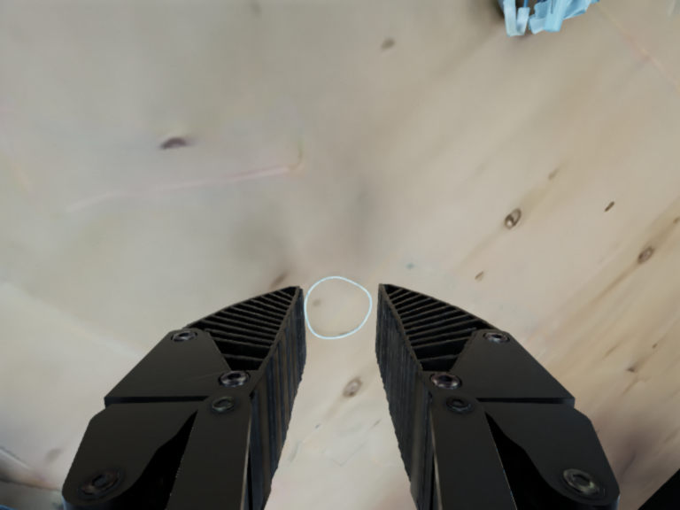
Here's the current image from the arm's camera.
Taking 1.1 inches as the threshold, is the point at 132,465 beyond it from the camera?
a: Yes b: No
a
Compared with the point at 242,321, is the point at 491,421 closer to the camera?
a: Yes b: No
a
Please tell me the depth of the point at 425,348 as seen from the camera.
a: 3.2 inches b: 0.3 inches c: 1.5 inches d: 0.7 inches
a
what depth is the point at 271,325 at
a: 6.2 inches b: 10.4 inches c: 3.7 inches
c
Farther one, the point at 204,331 or the point at 266,297?
a: the point at 204,331 b: the point at 266,297
b
How far is the point at 242,321 to the point at 204,331? Give it in inches.
0.5 inches
dist the point at 132,465 to the point at 266,297?
a: 4.1 inches b: 2.8 inches c: 1.9 inches d: 1.3 inches
b
